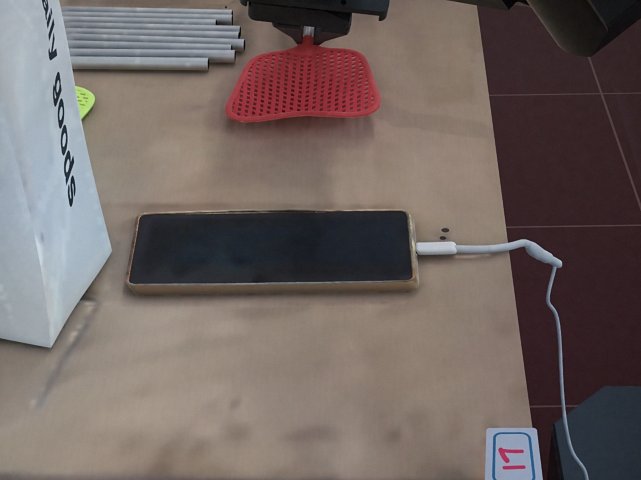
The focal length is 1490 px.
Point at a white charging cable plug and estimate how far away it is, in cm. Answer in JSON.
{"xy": [419, 249], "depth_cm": 90.0}
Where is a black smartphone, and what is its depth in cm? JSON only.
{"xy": [165, 266], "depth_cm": 88.7}
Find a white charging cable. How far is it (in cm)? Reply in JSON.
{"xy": [555, 262], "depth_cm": 94.0}
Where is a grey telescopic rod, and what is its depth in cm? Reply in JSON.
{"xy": [164, 63], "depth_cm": 110.7}
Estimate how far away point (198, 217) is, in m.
0.931
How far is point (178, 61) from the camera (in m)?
1.107
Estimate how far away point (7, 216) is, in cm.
79.5
